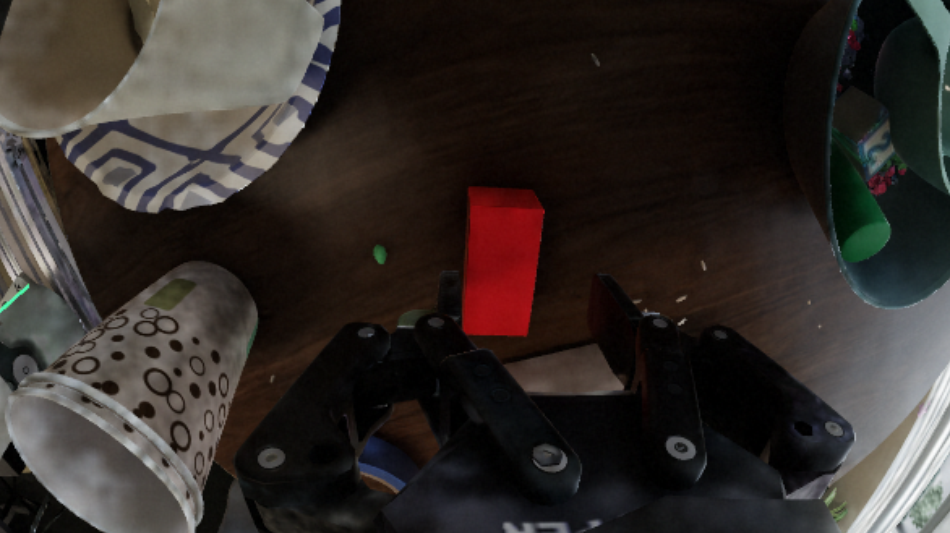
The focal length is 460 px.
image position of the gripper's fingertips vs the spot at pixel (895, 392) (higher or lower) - Higher.
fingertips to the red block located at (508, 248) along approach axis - 15 mm.
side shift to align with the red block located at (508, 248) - Left by 5 mm.
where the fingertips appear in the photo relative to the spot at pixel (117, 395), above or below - Above.
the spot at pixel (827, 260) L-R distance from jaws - Right by 203 mm.
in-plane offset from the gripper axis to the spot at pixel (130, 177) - Left by 166 mm / up by 51 mm.
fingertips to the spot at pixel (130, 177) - 174 mm.
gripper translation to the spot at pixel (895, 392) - Right by 392 mm / down by 128 mm / forward by 54 mm.
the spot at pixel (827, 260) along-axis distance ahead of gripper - 45 mm.
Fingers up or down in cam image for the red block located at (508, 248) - Up.
